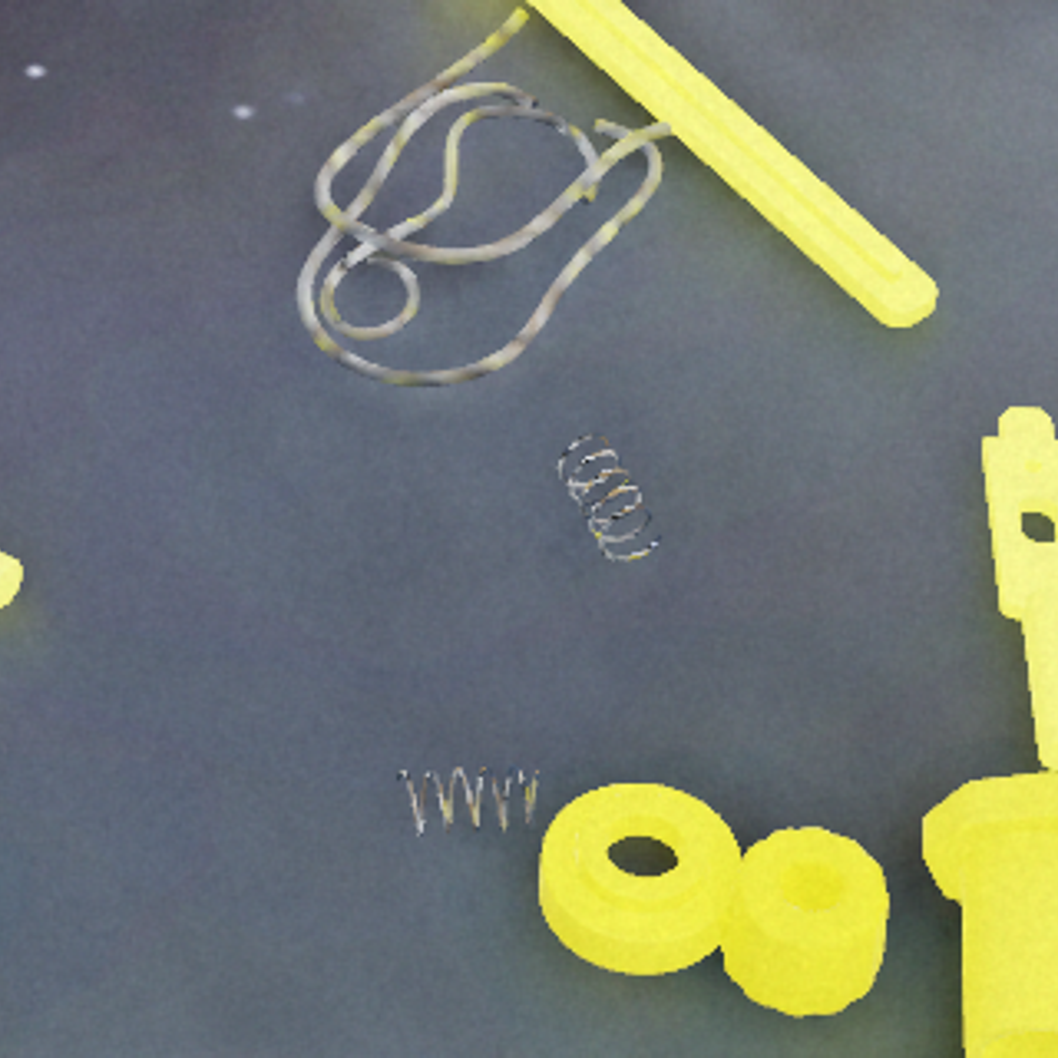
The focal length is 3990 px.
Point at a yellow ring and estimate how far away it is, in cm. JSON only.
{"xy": [583, 897], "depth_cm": 44.5}
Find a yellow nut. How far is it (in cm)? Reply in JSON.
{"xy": [791, 920], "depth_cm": 43.5}
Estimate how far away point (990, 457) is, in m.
0.494
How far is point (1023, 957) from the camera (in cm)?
42.8
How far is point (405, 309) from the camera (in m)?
0.513
